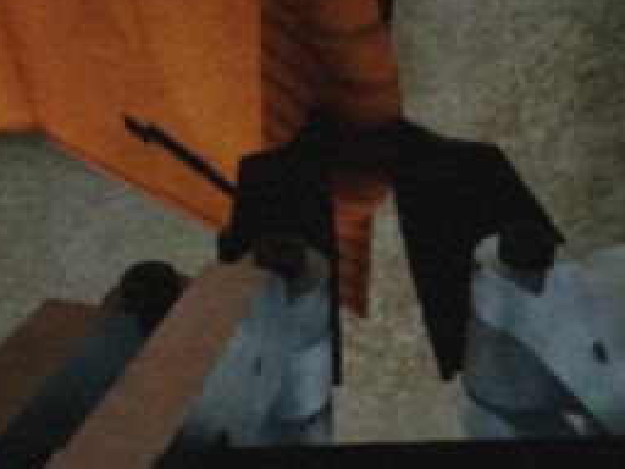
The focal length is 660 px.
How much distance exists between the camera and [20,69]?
239 millimetres

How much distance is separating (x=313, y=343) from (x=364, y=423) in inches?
16.16

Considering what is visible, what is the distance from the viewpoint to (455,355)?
0.082m

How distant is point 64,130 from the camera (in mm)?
238

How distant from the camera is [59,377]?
47mm

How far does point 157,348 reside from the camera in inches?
1.89

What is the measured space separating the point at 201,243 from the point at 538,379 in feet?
0.889

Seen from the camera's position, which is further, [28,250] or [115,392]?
[28,250]

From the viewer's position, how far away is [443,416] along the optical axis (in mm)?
486

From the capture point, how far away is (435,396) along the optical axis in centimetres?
46.9

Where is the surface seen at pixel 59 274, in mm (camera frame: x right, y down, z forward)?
(-121, 19, 314)

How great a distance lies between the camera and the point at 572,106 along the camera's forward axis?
1.164ft

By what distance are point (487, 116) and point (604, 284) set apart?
0.988 ft

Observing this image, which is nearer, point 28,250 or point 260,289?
point 260,289

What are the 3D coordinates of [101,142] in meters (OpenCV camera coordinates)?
(-0.072, -0.031, 0.220)

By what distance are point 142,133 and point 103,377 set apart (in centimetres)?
15.4

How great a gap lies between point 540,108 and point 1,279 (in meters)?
0.281

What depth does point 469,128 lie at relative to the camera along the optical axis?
1.121 ft

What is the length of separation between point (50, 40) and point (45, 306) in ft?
0.609

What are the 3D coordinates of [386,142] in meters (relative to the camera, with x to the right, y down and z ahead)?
(0.013, -0.016, 0.115)
